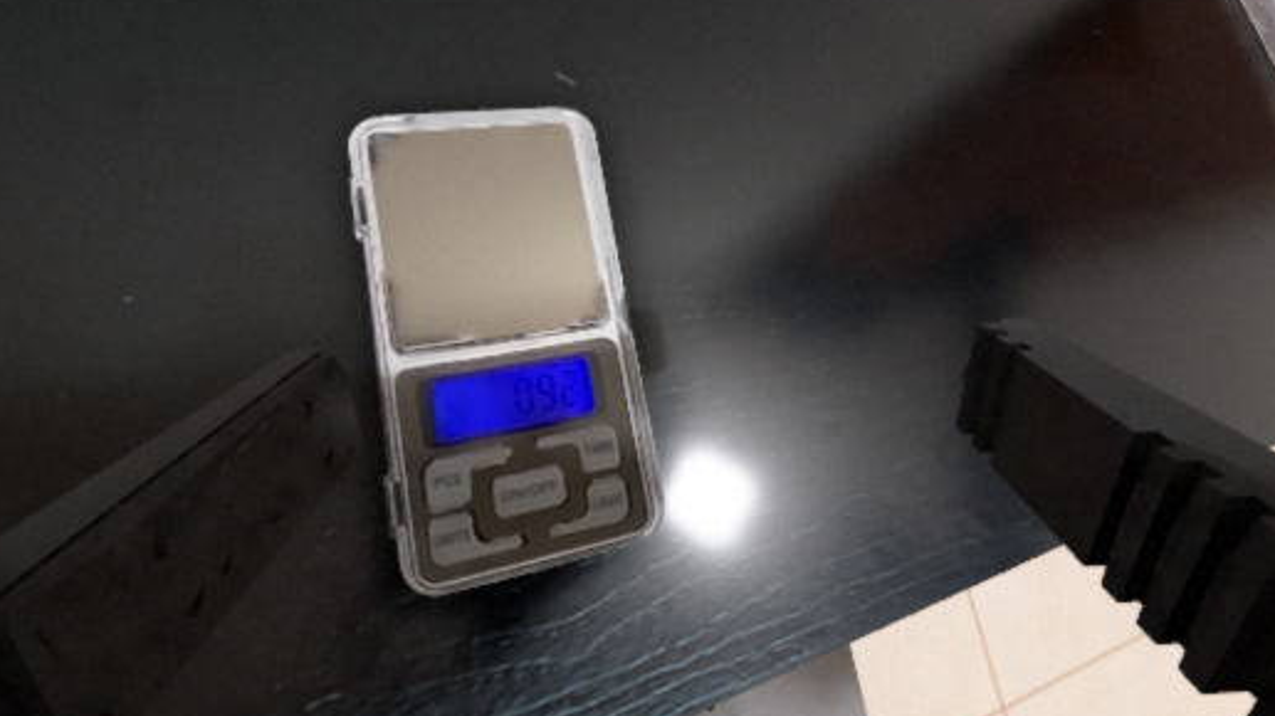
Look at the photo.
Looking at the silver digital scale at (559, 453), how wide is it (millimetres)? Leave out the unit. 61
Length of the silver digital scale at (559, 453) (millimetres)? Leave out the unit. 114
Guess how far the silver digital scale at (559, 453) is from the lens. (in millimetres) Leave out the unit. 125
